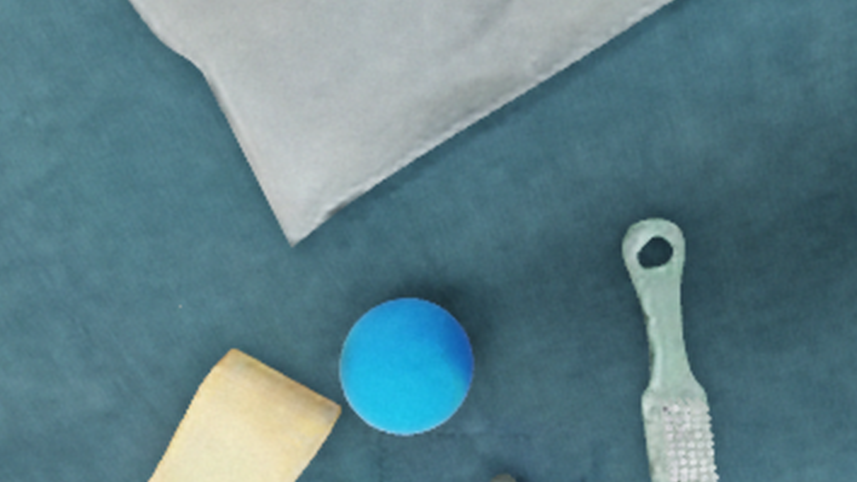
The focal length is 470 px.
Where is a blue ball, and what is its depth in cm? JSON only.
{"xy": [398, 345], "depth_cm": 20.0}
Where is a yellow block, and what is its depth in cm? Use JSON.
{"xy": [238, 425], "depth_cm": 24.5}
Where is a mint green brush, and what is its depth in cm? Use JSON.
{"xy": [674, 475], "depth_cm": 26.2}
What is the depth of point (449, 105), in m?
0.21
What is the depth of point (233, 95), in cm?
21.6
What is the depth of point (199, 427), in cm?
24.6
